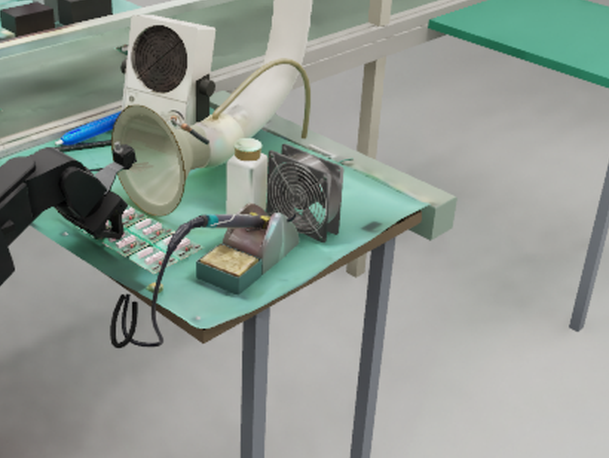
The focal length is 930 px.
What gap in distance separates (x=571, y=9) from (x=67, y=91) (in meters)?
1.46

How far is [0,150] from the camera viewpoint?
165.9 cm

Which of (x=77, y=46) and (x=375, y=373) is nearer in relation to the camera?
(x=375, y=373)

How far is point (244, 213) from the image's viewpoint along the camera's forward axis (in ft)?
4.65

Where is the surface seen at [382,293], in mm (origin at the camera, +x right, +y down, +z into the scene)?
(141, 117, 1676)

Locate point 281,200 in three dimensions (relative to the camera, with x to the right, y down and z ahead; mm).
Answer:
(-38, -48, 1536)

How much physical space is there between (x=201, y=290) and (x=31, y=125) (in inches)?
25.96

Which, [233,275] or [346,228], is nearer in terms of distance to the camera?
[233,275]

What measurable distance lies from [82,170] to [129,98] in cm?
45.1

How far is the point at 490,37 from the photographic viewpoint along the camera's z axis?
2.37m

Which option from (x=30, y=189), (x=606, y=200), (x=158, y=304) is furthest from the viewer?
(x=606, y=200)

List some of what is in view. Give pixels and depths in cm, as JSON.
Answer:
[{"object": "blue solder sucker", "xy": [91, 133], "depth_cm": 174.7}, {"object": "dark grey fan", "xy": [296, 170], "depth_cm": 149.5}, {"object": "soldering iron stand", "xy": [279, 235], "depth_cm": 139.8}, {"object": "black soldering iron cable", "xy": [173, 246], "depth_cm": 122.5}, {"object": "yellow cleaning sponge", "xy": [220, 262], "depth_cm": 136.8}]

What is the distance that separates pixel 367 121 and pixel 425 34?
0.927 ft

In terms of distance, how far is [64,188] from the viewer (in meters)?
1.29

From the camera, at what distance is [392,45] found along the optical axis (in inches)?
94.56

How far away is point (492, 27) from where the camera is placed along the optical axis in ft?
8.01

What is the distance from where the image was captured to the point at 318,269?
4.611 ft

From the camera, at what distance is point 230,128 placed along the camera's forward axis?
5.158 feet
